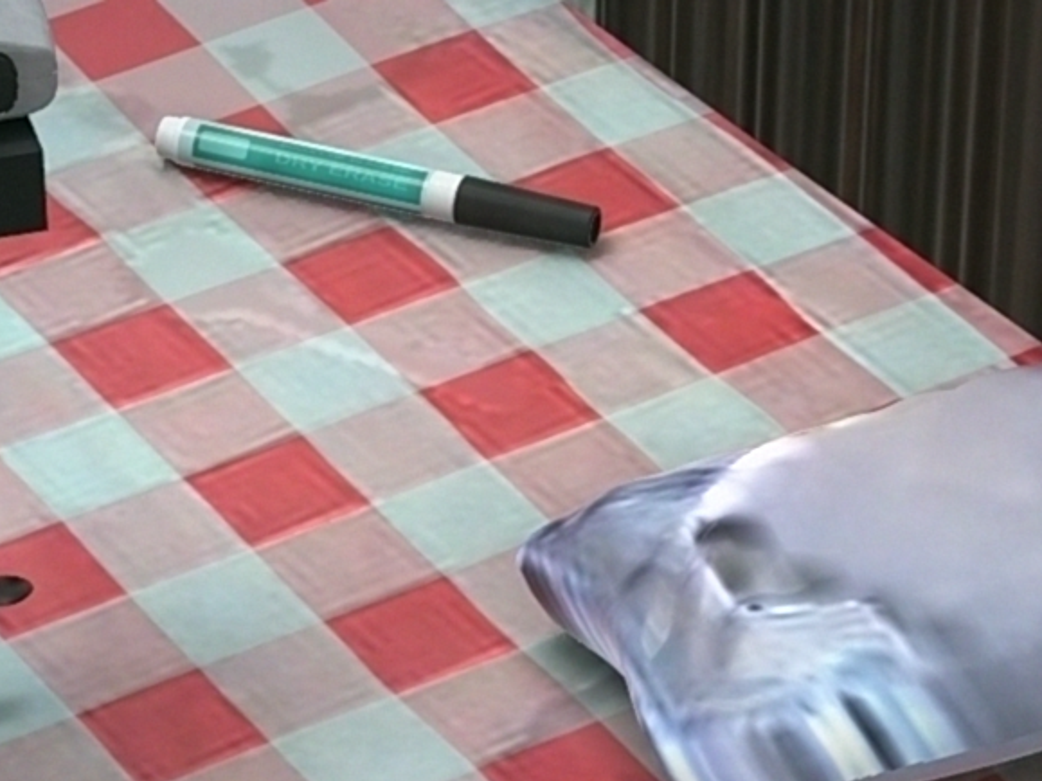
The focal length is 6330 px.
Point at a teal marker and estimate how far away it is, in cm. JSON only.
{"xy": [375, 171], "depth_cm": 198.0}
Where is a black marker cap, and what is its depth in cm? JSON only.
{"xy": [490, 213], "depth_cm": 197.1}
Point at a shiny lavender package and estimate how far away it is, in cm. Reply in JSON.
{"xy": [765, 612], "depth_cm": 175.0}
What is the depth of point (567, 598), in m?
1.785
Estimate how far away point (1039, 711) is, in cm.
176.2
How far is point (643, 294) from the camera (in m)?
1.958
